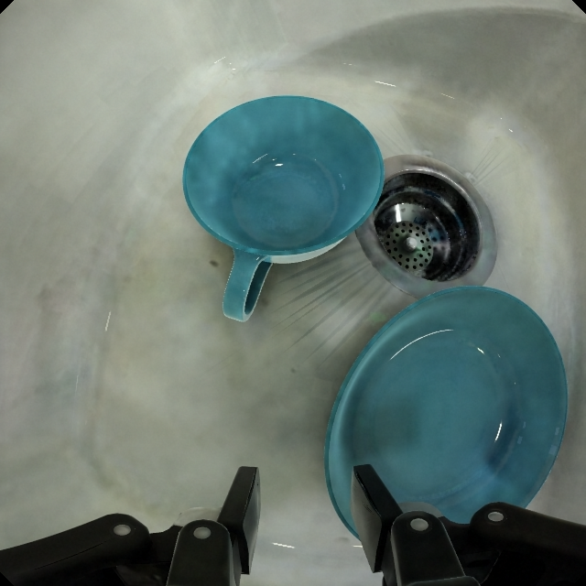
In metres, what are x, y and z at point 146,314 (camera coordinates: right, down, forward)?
(-0.094, 0.014, 0.163)

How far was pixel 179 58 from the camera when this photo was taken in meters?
0.163

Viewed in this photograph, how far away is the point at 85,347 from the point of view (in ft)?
0.491

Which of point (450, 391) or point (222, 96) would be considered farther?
point (222, 96)

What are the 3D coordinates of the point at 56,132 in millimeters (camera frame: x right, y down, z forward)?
(-129, -88, 95)

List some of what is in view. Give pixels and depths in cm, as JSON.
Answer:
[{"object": "teal cup", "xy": [260, 148], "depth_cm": 16.6}]

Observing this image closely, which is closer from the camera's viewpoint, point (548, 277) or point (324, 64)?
point (548, 277)

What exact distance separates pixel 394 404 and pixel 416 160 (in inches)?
6.73

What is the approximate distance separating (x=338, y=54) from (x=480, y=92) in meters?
0.134

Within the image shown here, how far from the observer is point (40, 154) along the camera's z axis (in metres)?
0.091

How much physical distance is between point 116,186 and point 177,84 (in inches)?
4.26

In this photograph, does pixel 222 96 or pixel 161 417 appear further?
pixel 222 96

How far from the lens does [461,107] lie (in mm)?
183

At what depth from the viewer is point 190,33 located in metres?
0.151

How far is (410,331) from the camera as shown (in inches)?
5.69

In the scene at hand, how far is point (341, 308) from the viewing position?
0.162 meters

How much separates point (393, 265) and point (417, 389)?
3.04 inches

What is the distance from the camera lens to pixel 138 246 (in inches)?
6.77
